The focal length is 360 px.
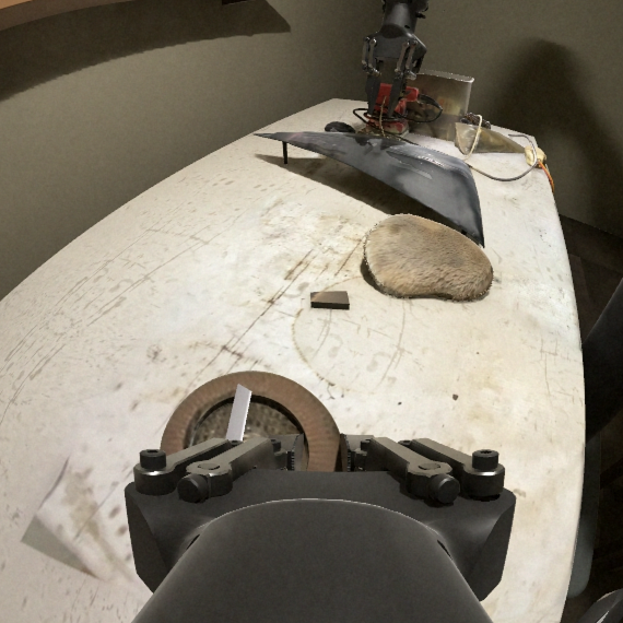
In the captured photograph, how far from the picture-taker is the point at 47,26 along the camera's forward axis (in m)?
0.373

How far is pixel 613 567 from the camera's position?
61.8 cm

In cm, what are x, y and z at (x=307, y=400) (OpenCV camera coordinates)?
(-0.2, 4.9, 19.5)

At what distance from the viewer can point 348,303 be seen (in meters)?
0.368

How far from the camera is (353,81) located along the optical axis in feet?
5.217

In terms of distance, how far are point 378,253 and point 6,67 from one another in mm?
689

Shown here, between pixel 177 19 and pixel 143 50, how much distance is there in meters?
0.133

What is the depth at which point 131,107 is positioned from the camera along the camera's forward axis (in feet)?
2.083

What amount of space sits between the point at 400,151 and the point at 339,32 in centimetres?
128.4

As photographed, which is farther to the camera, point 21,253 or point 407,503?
point 21,253

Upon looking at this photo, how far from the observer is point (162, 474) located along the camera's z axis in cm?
7.0

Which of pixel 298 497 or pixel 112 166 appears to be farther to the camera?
pixel 112 166

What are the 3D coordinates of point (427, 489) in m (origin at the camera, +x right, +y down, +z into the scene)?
(0.025, 0.039, 0.069)

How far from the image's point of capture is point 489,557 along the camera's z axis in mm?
56

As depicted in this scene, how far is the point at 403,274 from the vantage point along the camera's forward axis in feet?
1.237

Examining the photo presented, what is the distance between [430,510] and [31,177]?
29.48 inches

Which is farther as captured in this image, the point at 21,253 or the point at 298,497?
the point at 21,253
